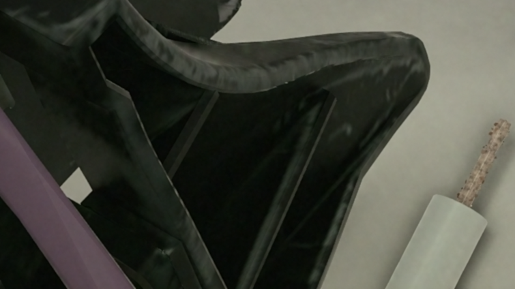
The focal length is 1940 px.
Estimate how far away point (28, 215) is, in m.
0.209
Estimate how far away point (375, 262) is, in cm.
48.5
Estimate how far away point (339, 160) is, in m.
0.367
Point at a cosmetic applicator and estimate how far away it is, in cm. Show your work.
Position in the image: (438, 241)
Edges: (432, 197), (486, 225)
Size in pixels = sqrt((486 - 432)^2 + (225 - 197)^2) = 61 px
Actual size: about 1.5 cm
Distance = focal length * actual size / size in pixels = 1940 * 1.5 / 61 = 47.7 cm
